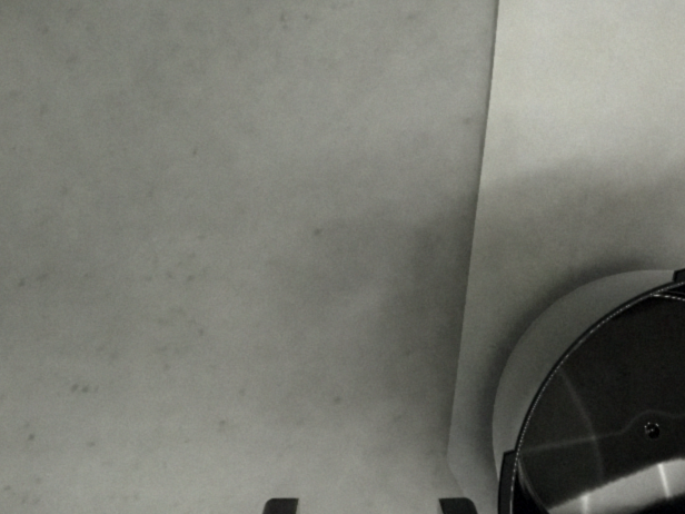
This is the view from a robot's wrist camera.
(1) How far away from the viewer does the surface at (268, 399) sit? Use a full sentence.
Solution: The z-distance from the camera to the surface at (268, 399) is 25.1 cm.
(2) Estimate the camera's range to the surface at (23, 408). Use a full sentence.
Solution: From where the picture was taken, the surface at (23, 408) is about 26.2 cm away.
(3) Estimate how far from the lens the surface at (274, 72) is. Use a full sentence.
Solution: The camera is separated from the surface at (274, 72) by 24.8 cm.
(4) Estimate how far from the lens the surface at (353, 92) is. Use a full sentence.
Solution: From the lens, the surface at (353, 92) is about 24.4 cm away.
